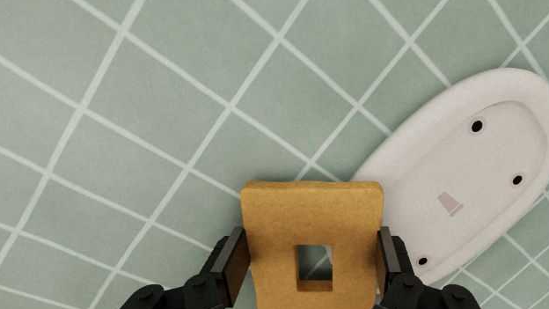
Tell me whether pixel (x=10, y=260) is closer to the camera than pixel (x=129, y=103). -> No.
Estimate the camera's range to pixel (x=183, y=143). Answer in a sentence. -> It's about 15.1 centimeters away.
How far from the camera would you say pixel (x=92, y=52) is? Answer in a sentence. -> It's roughly 14.0 centimeters from the lens.
